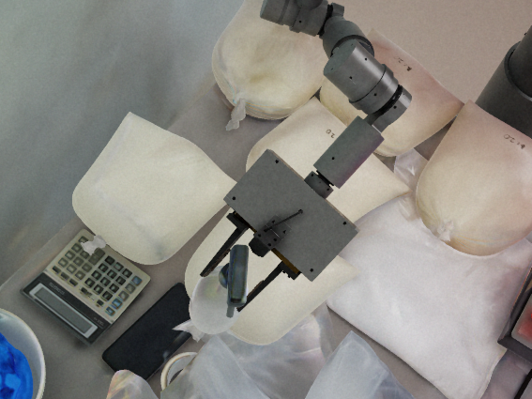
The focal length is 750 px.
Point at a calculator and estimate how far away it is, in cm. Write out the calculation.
Position in the image: (94, 295)
Endpoints: (57, 321), (112, 249)
Size in pixels = √((112 − 57)² + (321 − 249)²) = 91 px
True size ≈ 15.4 cm
Distance from the camera = focal length × true size ÷ size in pixels = 750 × 15.4 ÷ 91 = 126.9 cm
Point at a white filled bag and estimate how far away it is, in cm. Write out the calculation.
Position in the image: (122, 190)
Endpoints: (113, 248), (189, 140)
Size in pixels = √((189 − 113)² + (248 − 140)²) = 132 px
True size ≈ 21.8 cm
Distance from the camera = focal length × true size ÷ size in pixels = 750 × 21.8 ÷ 132 = 123.9 cm
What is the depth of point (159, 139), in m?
1.245
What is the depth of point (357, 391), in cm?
101.1
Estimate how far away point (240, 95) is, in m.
1.351
